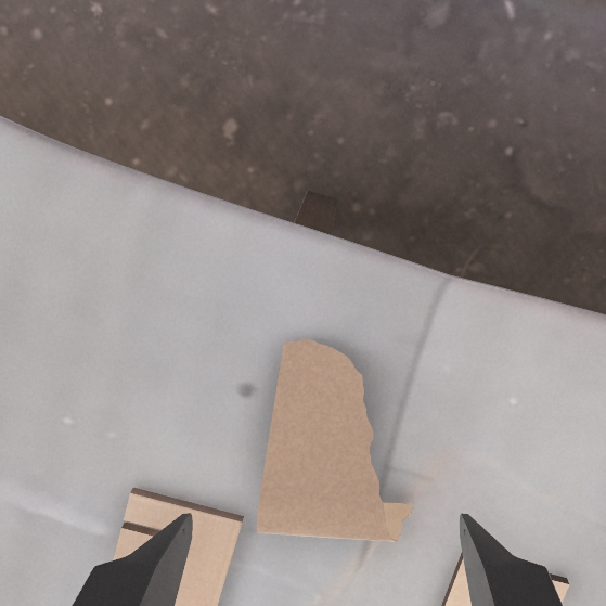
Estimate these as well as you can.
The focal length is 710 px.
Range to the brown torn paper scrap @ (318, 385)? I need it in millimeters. 201 millimeters
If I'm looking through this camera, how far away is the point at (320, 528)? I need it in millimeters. 195 millimeters
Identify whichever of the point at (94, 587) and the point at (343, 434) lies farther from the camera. The point at (343, 434)
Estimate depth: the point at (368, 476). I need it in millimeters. 194 millimeters
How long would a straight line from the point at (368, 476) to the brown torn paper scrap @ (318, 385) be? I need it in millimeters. 28 millimeters
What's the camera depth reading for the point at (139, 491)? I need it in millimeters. 223 millimeters
